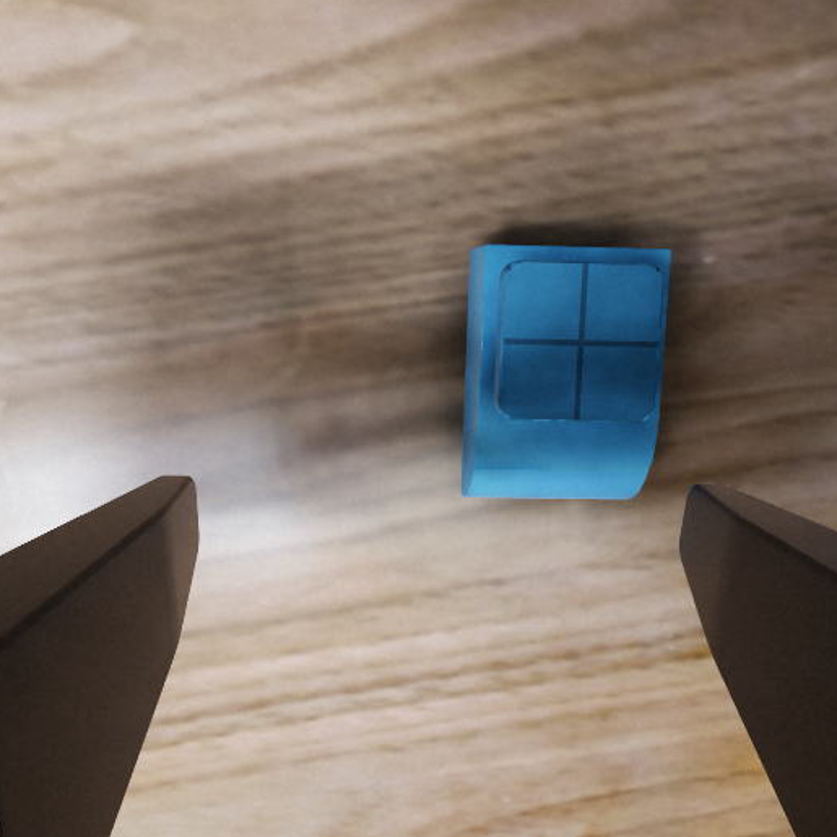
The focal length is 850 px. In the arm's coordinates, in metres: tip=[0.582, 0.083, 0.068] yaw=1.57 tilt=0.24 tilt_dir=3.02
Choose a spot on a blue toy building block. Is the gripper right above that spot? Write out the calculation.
Blue toy building block: at (577, 439)
Where the gripper would land: (411, 440)
Error right in the picture ≈ 0.027 m
Error up in the picture ≈ 0.004 m
Picture right, in the arm's axes = (cos(yaw), sin(yaw)) = (cos(1.57), sin(1.57)) = (0.001, 1.000)
Picture up, in the arm's axes = (-sin(yaw), cos(yaw)) = (-1.000, 0.001)
Move = error right · picture right + error up · picture up = 0.027 · (0.001, 1.000) + 0.004 · (-1.000, 0.001) = (-0.004, 0.027) m
New position = tip + move = (0.582, 0.083) + (-0.004, 0.027) = (0.578, 0.110) m
Length of the move = √((-0.004)² + 0.027²) = 0.027 m
Lined up (within 0.02 m)? 0.027 ≥ 0.02, so no
